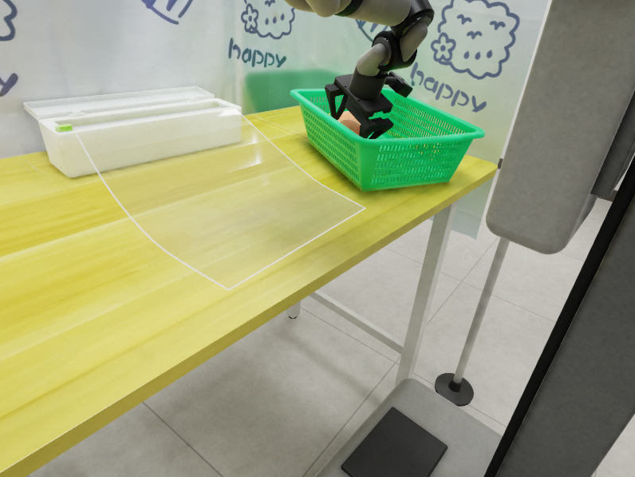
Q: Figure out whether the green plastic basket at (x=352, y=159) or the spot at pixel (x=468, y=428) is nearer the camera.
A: The green plastic basket at (x=352, y=159).
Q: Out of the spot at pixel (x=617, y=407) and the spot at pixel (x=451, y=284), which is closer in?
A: The spot at pixel (x=617, y=407).
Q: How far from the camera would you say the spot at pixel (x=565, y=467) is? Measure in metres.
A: 0.562 m.
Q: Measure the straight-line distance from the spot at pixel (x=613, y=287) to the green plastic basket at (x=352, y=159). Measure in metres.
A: 0.428 m.
